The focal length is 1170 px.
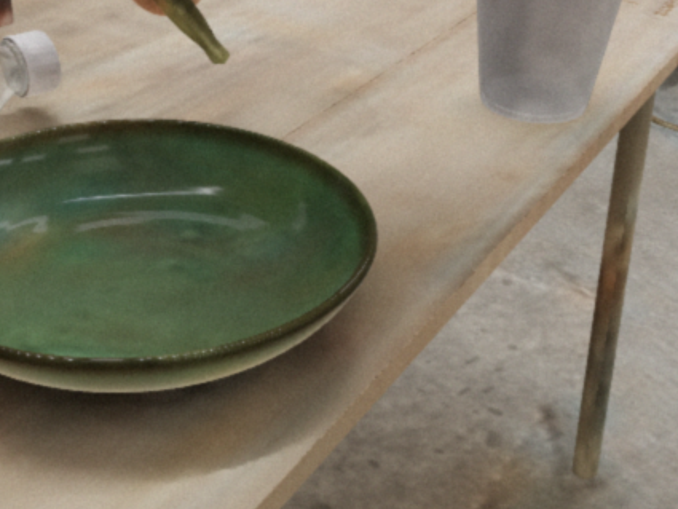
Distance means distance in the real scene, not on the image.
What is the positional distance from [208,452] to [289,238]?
0.441ft

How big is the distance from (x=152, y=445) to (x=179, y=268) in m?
0.110

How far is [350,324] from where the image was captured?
1.620 ft

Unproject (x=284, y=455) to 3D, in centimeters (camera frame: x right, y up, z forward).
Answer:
(-2.0, -7.2, 41.9)

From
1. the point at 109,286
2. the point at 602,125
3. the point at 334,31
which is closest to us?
the point at 109,286

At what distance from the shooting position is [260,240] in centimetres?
53.0

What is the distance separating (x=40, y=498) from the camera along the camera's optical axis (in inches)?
15.55

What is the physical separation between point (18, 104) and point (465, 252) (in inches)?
11.14

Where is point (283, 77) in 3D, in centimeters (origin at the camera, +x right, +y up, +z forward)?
(-3.4, 10.8, 72.8)

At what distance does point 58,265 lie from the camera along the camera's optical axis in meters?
0.509

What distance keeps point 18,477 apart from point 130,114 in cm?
30.9

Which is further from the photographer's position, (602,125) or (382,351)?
(602,125)

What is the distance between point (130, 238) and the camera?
532mm

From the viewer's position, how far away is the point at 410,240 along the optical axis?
559 millimetres

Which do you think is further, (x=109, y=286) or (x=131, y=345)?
(x=109, y=286)

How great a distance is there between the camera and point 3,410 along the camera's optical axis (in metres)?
0.435

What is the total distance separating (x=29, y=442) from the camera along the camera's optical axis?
1.378 ft
